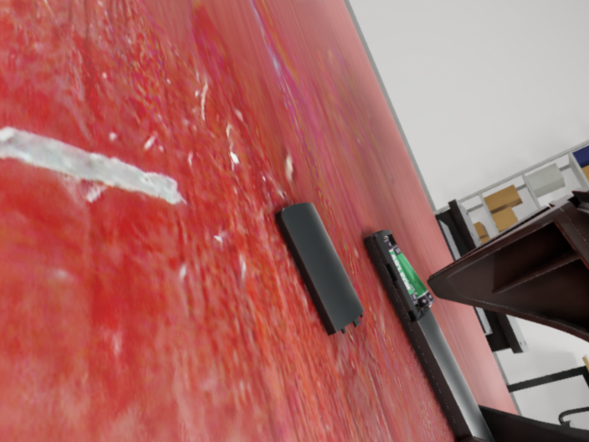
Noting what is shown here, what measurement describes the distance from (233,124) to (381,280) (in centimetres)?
12.6

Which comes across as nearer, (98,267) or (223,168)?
(98,267)

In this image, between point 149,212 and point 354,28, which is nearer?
point 149,212

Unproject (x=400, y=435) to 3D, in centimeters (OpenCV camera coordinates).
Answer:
(4.8, 9.7, 19.0)

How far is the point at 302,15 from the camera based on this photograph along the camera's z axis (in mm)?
382

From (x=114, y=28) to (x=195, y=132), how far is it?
42 millimetres

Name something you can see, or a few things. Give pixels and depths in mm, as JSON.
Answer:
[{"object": "black remote control", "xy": [461, 410], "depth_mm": 238}, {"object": "black battery cover", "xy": [321, 279], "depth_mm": 180}]

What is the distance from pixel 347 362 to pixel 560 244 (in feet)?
0.43

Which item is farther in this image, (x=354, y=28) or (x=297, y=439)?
(x=354, y=28)

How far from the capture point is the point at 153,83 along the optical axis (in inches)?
6.11

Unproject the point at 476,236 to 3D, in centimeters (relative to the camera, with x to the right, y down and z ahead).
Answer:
(24.0, 2.1, 56.7)

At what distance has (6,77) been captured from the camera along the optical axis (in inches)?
4.19

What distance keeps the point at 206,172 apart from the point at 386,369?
0.425ft

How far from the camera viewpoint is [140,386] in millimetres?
98

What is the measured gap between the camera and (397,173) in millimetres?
427

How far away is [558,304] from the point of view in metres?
0.23

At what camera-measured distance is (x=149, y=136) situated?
140mm

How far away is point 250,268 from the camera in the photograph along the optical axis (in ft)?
0.50
